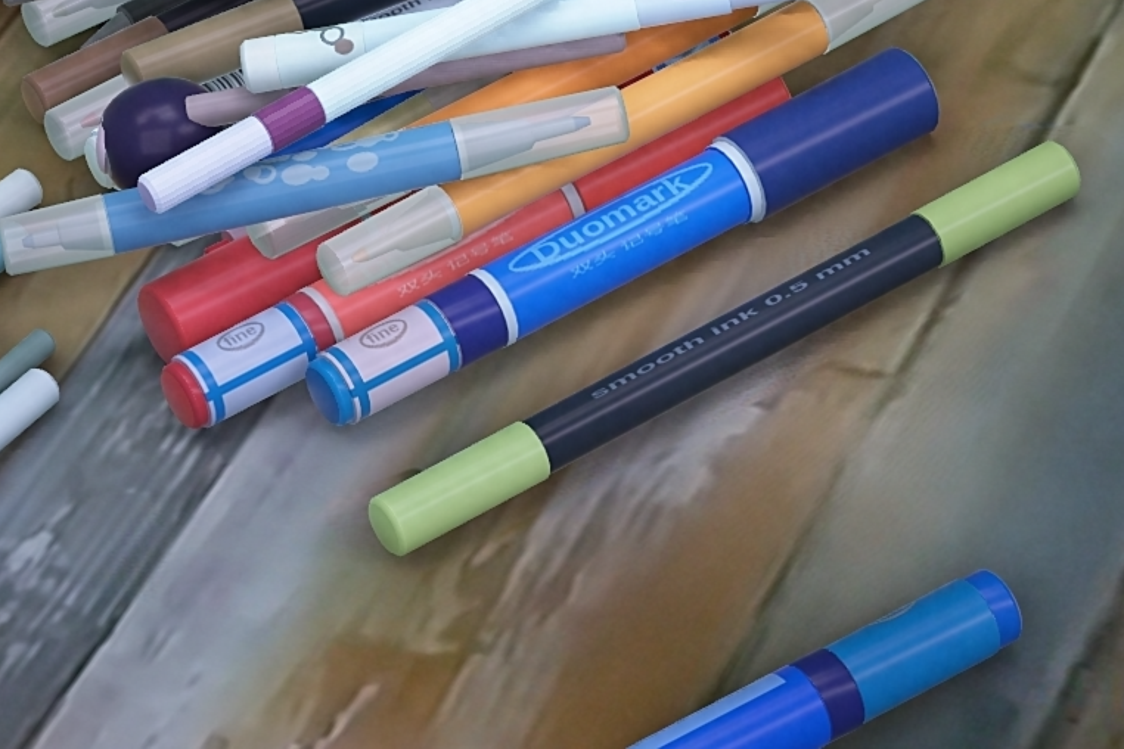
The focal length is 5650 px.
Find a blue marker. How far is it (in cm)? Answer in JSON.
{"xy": [568, 276], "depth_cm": 114.3}
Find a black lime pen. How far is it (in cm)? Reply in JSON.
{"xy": [834, 282], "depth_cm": 113.7}
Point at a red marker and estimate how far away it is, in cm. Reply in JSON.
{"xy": [360, 254], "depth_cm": 113.2}
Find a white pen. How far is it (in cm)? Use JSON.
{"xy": [562, 12], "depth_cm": 116.0}
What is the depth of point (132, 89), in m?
1.18
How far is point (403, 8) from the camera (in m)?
1.21
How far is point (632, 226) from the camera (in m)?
1.15
